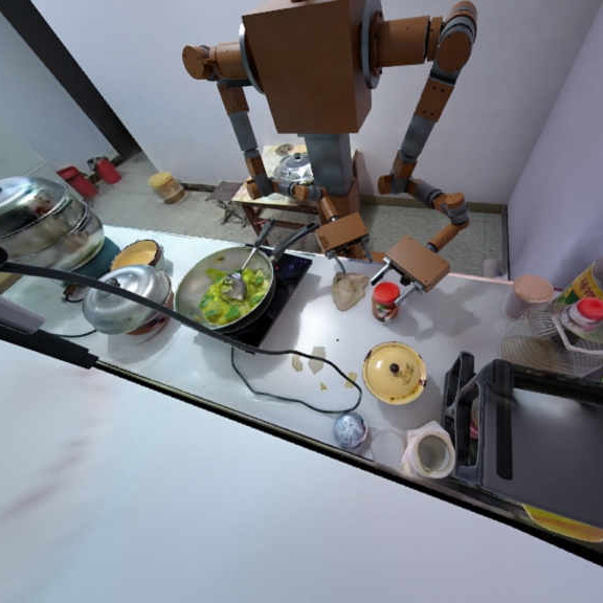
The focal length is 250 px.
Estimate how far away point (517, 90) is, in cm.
141.8
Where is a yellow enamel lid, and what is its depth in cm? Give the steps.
Pixel: (400, 363)
Edges: (361, 373), (426, 373)
Size in pixels = 426 - 361 = 65 px
True size: about 15.6 cm
Depth = focal length * true size / size in pixels = 250 * 15.6 / 65 = 60.0 cm
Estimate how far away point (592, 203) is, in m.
0.911
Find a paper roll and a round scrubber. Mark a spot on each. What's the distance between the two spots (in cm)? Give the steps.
Paper roll: pixel (443, 459), depth: about 43.7 cm
Round scrubber: pixel (345, 430), depth: about 59.7 cm
Gap in the image plane: about 16.7 cm
Depth gap = 59.7 - 43.7 = 16.0 cm
Total distance = sqrt(gap in the image plane^2 + depth gap^2) = sqrt(16.7^2 + 16.0^2) = 23.1 cm
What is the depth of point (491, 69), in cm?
138.2
